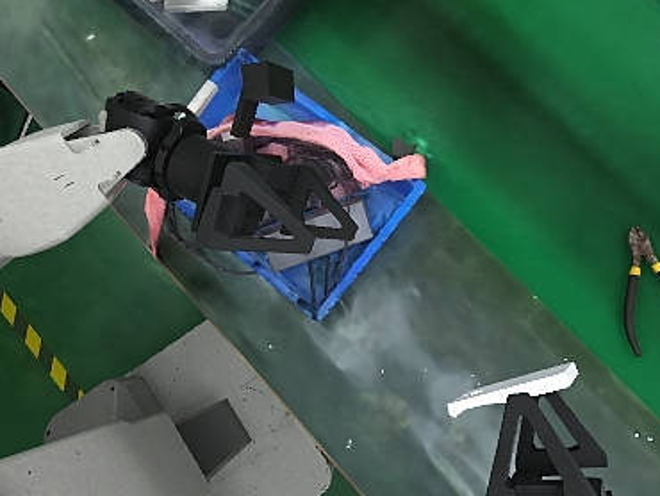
Input: The black handled pliers located at (643, 248) are how far from the spot at (170, 445), in millimetres? Tell me briefly.
Output: About 713mm, straight-line.
Input: How far back from the lens is the pink mesh fabric located at (348, 148), in millimetres? Tell me briefly.
Output: Roughly 545mm.
Input: distance between the spot at (519, 396) and the white plastic casing located at (503, 389), in millimetres? Tell me briefly.
Output: Around 12mm.
